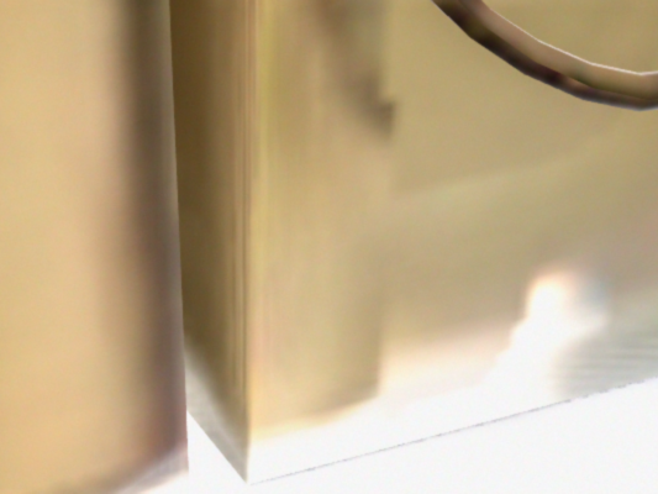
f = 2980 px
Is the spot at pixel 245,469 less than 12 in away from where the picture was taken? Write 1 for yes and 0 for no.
0
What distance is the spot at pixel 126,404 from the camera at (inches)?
The depth is 25.9 in.
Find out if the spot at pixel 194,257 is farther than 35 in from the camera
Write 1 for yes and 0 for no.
0
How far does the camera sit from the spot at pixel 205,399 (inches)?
The spot at pixel 205,399 sits about 27.3 in away.
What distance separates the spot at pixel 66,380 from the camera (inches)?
It's roughly 25.4 in from the lens.
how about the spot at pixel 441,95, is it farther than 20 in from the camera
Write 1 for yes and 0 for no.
1
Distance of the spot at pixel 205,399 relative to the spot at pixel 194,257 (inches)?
~1.4 in
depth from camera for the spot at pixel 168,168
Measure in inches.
I'd estimate 25.0 in.
